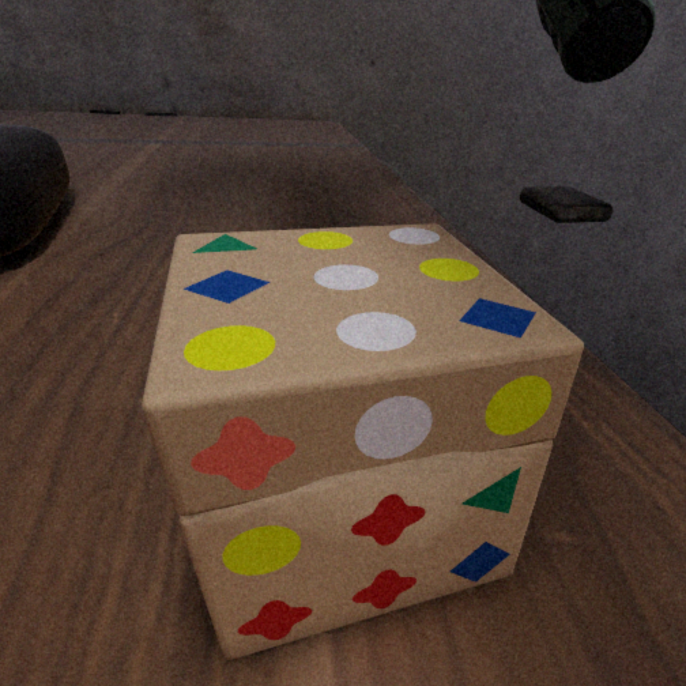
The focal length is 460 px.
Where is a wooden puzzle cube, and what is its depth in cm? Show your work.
Position in the image: (369, 436)
Opposite edges: (159, 461), (575, 336)
Size in pixels = sqrt((575 - 159)^2 + (461 - 336)^2) = 434 px
Physical size ≈ 5.5 cm
Distance = focal length * physical size / size in pixels = 460 * 5.5 / 434 = 5.8 cm
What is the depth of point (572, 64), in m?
0.354
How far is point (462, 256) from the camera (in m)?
0.089
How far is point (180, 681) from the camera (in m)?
0.076
